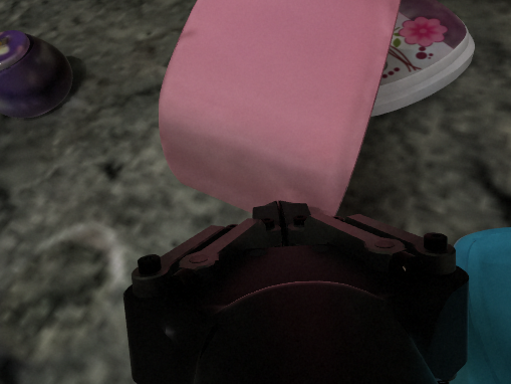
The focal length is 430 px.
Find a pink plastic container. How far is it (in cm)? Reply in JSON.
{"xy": [304, 110], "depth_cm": 19.3}
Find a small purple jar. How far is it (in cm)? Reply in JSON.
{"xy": [39, 66], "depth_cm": 45.0}
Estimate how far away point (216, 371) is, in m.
0.07
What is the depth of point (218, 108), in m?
0.20
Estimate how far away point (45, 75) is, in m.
0.45
